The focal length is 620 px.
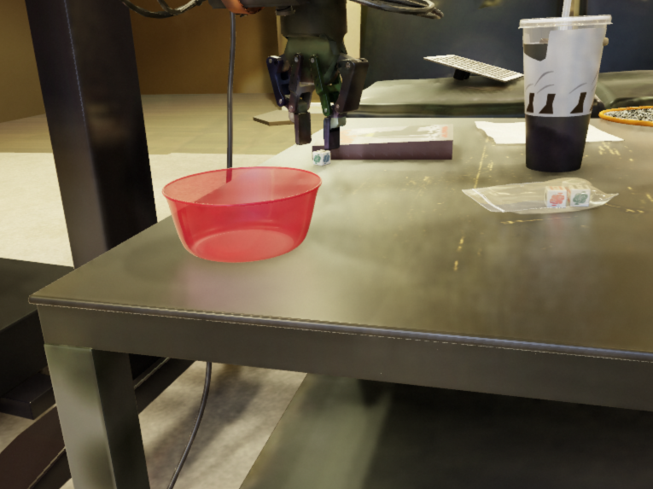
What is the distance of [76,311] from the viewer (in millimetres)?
406

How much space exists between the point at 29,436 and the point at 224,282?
1.420ft

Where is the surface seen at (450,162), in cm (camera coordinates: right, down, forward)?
(14.7, -9.7, 73.5)

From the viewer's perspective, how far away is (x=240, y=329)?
37.6 cm

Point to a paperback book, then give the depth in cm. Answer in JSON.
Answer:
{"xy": [354, 140], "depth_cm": 78.5}

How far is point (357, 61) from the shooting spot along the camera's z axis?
2.166ft

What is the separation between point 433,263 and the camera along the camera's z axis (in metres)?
0.431

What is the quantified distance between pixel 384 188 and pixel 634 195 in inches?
9.20

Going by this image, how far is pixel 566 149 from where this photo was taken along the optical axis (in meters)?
0.654

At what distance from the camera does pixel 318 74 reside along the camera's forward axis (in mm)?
686

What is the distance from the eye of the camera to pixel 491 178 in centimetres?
65.2

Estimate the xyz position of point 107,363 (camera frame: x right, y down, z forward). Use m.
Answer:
(-0.149, 0.082, 0.429)

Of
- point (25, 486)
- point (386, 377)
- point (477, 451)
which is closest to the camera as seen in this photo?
point (386, 377)

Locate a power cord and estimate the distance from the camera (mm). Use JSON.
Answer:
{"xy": [230, 78], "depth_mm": 858}

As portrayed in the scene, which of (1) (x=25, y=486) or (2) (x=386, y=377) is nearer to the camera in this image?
(2) (x=386, y=377)

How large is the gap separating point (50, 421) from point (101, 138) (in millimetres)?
330

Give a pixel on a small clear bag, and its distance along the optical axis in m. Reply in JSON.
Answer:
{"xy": [544, 197], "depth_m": 0.523}

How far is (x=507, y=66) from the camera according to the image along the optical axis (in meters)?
1.819

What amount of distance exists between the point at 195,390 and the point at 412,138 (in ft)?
1.821

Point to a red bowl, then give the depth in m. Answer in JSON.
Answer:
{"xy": [230, 217], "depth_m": 0.419}

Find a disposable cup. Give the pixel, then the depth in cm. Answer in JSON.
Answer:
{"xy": [556, 98], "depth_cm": 63.2}

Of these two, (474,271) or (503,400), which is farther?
(503,400)
